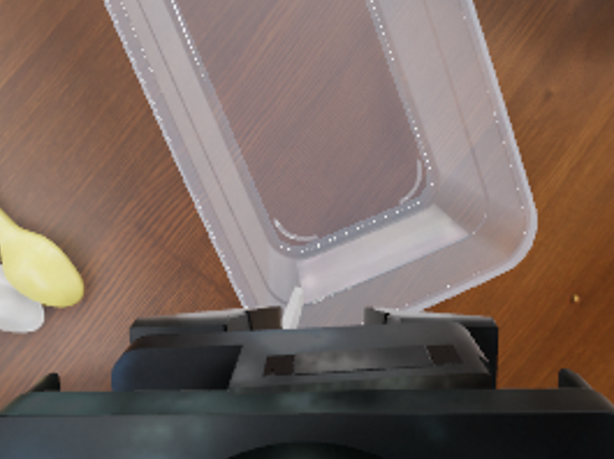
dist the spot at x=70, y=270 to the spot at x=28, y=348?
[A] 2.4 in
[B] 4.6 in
[A]
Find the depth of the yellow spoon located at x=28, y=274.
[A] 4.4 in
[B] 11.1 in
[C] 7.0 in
[B]
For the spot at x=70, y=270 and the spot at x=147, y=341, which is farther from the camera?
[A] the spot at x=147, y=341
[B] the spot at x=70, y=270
[B]
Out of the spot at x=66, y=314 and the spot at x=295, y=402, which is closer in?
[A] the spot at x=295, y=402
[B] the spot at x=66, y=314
[A]
